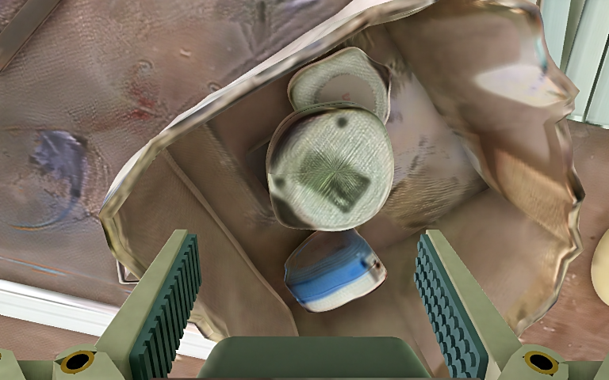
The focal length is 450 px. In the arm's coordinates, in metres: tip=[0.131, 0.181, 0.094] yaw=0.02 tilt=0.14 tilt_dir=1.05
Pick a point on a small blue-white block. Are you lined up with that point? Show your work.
Small blue-white block: pixel (321, 285)
Going straight down, the gripper lands at: (295, 182)
Gap right in the image ≈ 0.015 m
Gap up in the image ≈ -0.063 m
Image right, in the arm's axes = (cos(yaw), sin(yaw)) = (cos(0.02), sin(0.02)) = (1.000, 0.020)
Image up, in the arm's axes = (-sin(yaw), cos(yaw)) = (-0.020, 1.000)
Move = gap right × image right + gap up × image up = 0.015 × (1.000, 0.020) + (-0.063) × (-0.020, 1.000) = (0.016, -0.063) m
Target = tip + move = (0.131, 0.181) + (0.016, -0.063) = (0.147, 0.118) m
Distance to move = √(0.016² + (-0.063)²) = 0.065 m
Lined up (within 0.02 m)? 0.065 ≥ 0.02, so no
